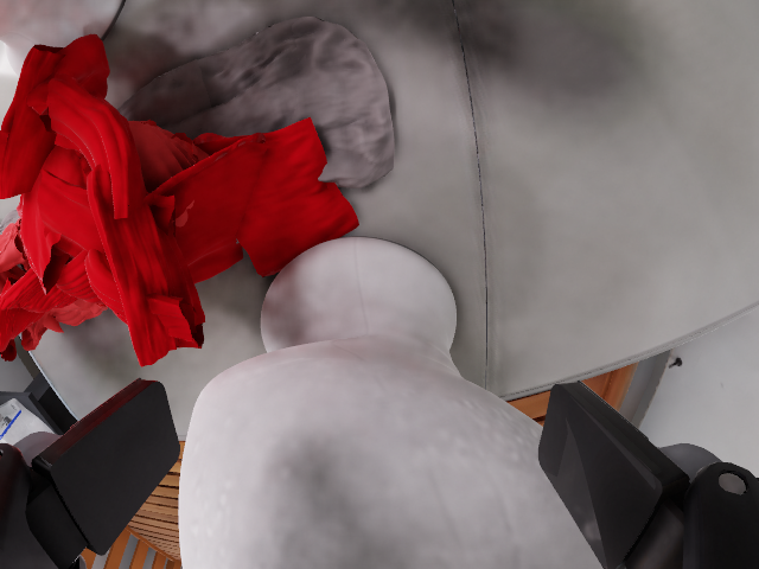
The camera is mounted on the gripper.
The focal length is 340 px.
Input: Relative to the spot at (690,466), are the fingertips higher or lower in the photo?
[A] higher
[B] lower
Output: A
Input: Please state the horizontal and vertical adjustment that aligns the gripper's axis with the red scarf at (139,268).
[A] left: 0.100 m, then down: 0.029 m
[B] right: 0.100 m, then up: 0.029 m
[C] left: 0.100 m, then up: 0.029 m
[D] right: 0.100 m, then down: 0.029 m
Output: C
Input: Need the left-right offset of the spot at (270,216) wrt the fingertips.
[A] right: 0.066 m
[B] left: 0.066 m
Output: B
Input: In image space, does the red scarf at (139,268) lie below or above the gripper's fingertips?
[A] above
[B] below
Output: A
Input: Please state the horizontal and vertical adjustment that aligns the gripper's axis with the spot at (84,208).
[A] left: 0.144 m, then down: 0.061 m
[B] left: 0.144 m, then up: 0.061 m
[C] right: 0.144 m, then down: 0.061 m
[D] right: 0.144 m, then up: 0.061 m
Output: B
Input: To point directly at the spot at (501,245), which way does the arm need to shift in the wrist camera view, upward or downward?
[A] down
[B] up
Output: B
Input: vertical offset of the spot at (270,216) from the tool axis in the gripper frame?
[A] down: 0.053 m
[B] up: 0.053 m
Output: B
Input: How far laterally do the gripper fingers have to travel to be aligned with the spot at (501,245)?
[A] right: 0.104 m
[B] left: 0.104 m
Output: A
